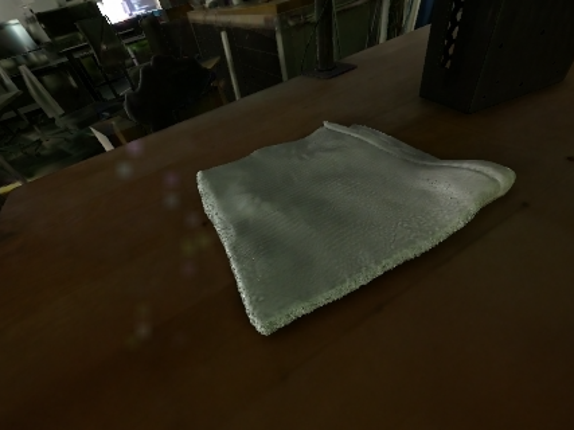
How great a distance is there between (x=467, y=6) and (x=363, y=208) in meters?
0.240

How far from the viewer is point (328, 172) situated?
25.7 cm

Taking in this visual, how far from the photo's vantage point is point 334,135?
0.312 meters

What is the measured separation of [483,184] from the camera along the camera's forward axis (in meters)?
0.194

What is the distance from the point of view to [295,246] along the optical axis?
7.60 inches

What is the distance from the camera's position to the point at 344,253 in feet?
0.606

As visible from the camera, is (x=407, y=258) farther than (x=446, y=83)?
No

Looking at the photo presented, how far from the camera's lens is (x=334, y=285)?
0.167 metres

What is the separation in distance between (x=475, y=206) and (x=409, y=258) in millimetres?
60

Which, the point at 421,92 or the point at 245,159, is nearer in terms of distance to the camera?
the point at 245,159

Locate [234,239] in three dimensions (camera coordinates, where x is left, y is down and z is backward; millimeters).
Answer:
(41, 20, -201)

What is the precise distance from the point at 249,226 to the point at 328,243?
2.55 inches

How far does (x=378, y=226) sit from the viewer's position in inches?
7.80

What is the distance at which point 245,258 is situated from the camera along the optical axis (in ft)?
0.606

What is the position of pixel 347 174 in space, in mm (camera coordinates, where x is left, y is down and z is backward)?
(-57, -38, -251)

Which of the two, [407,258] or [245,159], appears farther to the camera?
[245,159]

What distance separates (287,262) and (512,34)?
12.39 inches

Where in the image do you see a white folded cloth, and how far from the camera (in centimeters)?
[351, 196], 22.6 centimeters
